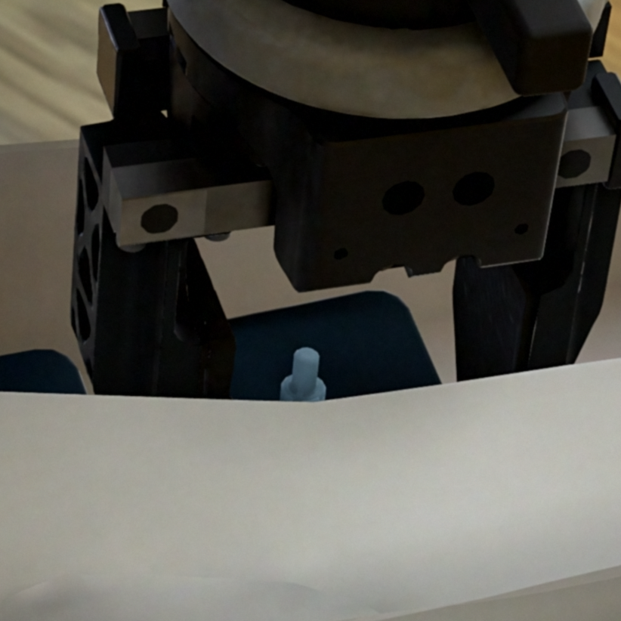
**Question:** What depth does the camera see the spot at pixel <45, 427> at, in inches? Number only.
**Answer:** 16.9

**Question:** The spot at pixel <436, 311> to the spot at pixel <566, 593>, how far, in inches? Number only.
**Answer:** 4.9

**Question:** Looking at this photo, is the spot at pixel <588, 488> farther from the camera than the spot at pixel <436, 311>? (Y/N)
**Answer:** N

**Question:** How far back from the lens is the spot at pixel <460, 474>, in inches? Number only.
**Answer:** 17.2

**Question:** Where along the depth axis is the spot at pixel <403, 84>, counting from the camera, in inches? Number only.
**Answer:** 16.3

